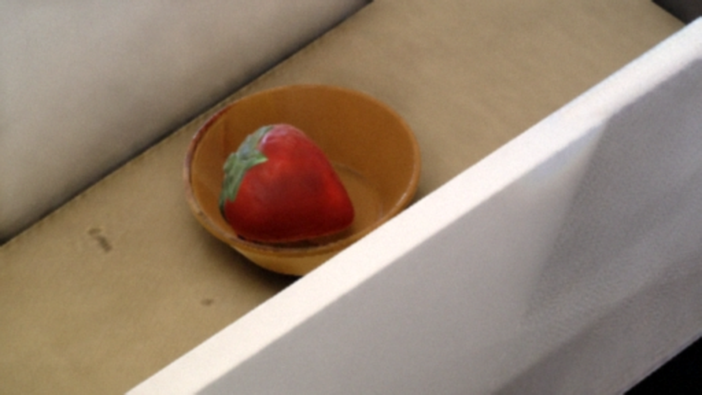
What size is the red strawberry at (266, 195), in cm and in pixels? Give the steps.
Real span ~ 3.9 cm
Endpoints: (223, 218), (330, 164)
Span in the image = sqrt((330 - 223)**2 + (218 - 164)**2) = 120 px
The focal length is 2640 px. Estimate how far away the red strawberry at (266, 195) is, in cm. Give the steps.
Depth = focal length * real span / span in the image = 2640 * 3.9 / 120 = 85.8 cm
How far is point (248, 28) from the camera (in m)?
0.923
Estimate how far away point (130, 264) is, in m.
0.880
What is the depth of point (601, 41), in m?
0.935
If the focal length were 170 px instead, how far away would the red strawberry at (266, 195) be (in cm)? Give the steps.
Depth = focal length * real span / span in the image = 170 * 3.9 / 120 = 5.5 cm
